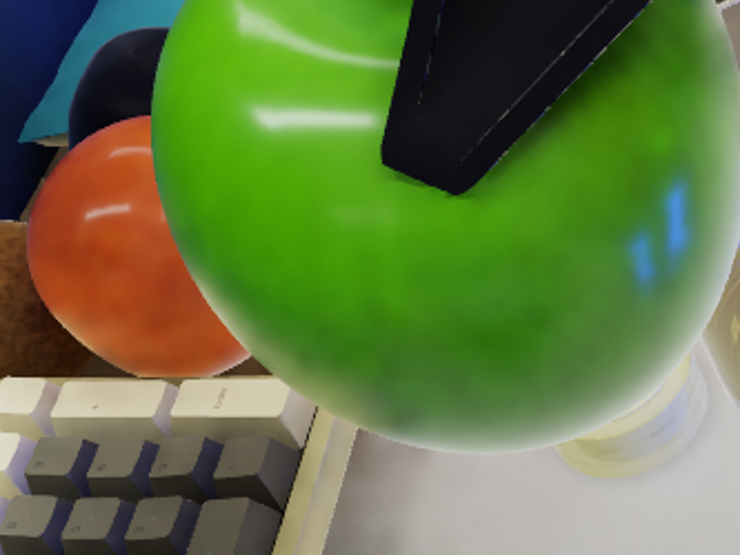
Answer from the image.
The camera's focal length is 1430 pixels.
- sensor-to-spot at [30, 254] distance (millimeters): 407
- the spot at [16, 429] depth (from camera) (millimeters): 405
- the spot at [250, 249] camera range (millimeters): 161
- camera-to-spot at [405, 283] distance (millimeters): 153
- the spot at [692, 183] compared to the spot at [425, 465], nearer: spot at [692, 183]
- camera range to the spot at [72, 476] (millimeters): 383
